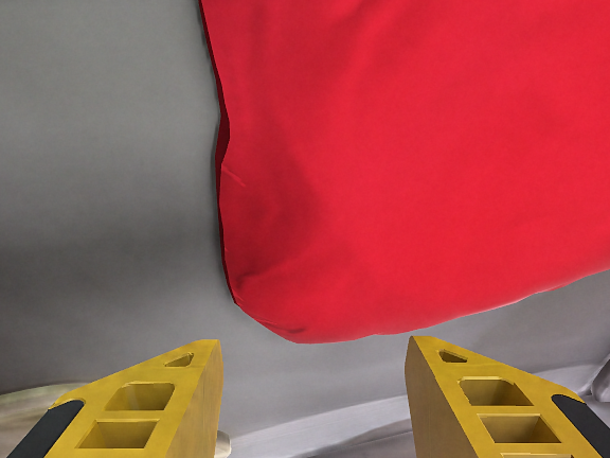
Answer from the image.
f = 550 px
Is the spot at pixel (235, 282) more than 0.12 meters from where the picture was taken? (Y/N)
Y
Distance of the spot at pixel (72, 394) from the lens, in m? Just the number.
0.104
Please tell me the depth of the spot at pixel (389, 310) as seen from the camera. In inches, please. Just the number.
8.7
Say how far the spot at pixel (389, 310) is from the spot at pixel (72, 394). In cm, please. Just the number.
14.0
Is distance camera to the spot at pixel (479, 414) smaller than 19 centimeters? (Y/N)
Y
